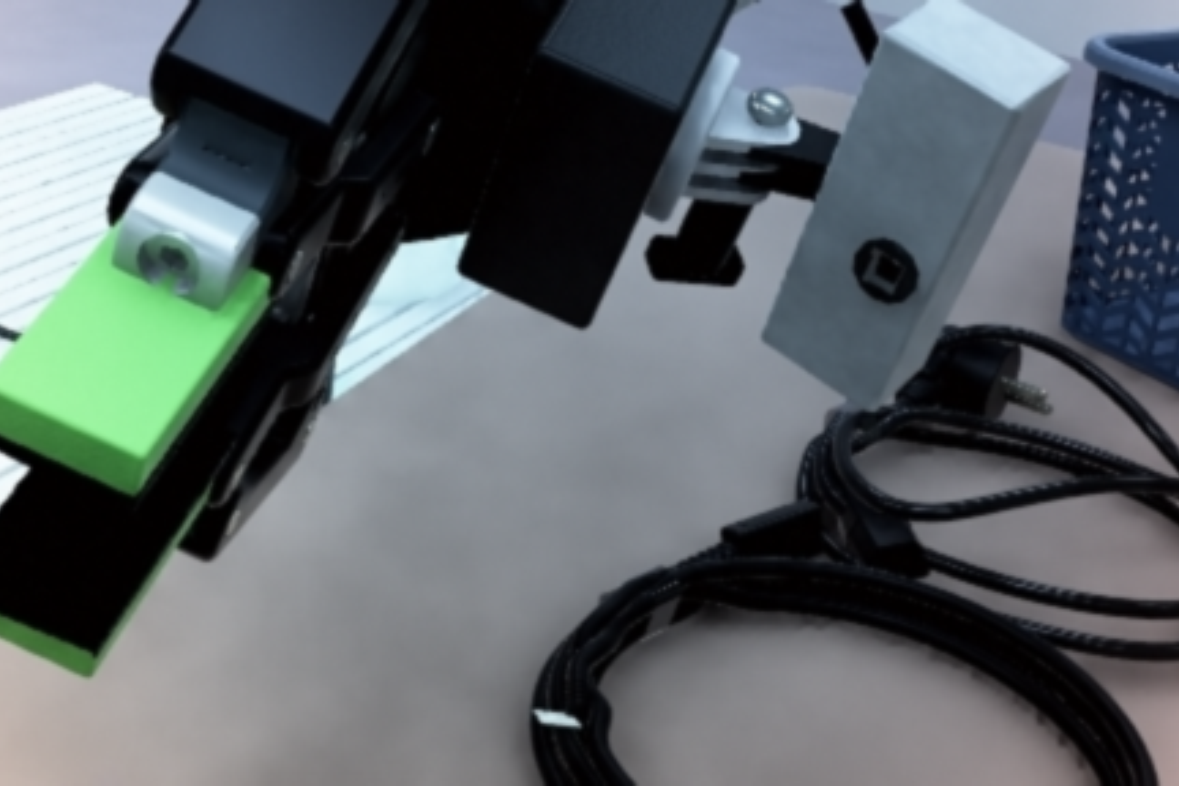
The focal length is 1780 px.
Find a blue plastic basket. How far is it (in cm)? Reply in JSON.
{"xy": [1123, 64], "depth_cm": 73.3}
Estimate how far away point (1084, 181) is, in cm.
77.8
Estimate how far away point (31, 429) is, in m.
0.222
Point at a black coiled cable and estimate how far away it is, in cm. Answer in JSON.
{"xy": [940, 620], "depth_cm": 54.8}
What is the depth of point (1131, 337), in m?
0.771
